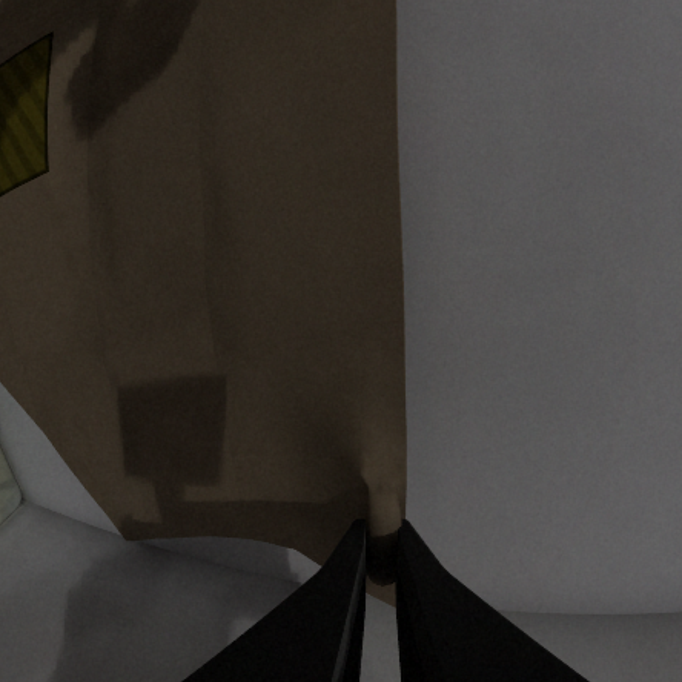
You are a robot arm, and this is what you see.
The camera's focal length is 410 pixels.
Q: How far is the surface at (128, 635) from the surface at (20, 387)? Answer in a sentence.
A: distance from the surface at (128, 635) to the surface at (20, 387) is roughly 6.6 inches
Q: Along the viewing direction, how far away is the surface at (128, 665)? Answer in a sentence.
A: The estimated depth of the surface at (128, 665) from the camera is 6.5 inches.
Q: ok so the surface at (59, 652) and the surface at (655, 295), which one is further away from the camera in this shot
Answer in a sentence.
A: Of the surface at (59, 652) and the surface at (655, 295), the one with the larger depth is the surface at (59, 652).
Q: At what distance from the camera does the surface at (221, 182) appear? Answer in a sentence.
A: Seen from the camera, the surface at (221, 182) lies at a depth of 4.8 inches.
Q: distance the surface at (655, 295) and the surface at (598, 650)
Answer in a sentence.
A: The vector from the surface at (655, 295) to the surface at (598, 650) has a length of 8.0 inches.
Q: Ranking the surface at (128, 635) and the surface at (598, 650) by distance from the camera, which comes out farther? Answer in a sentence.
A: Measured from the camera, the farther of the surface at (128, 635) and the surface at (598, 650) is the surface at (128, 635).
